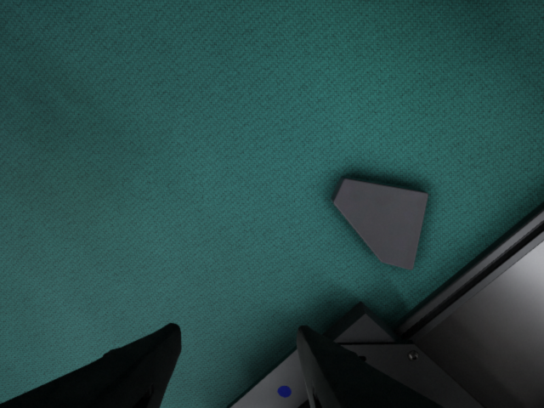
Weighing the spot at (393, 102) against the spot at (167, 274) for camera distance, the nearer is the spot at (393, 102).
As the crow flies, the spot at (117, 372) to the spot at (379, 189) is 21 centimeters.
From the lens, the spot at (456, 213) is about 27 centimeters away.
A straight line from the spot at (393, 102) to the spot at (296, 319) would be 19 centimeters long.
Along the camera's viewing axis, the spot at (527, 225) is 26 centimeters out.
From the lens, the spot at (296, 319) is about 30 centimeters away.
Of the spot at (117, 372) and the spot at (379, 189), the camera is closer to the spot at (117, 372).
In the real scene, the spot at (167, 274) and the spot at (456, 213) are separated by 23 centimeters, point to point.
